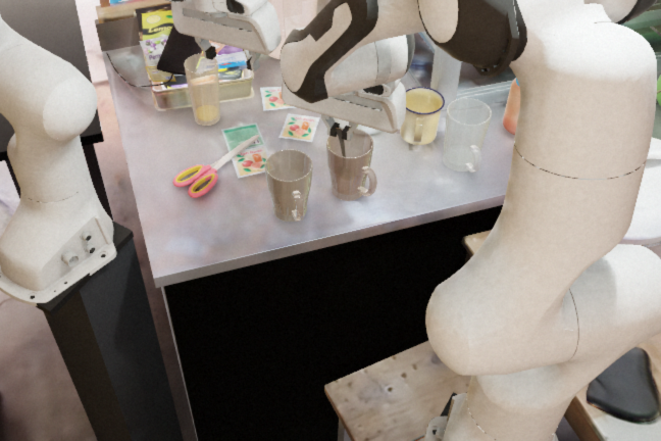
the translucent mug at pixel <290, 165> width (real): 7 centimetres
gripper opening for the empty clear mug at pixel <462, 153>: 7 centimetres
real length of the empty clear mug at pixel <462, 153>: 13 centimetres
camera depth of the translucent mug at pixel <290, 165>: 134 centimetres
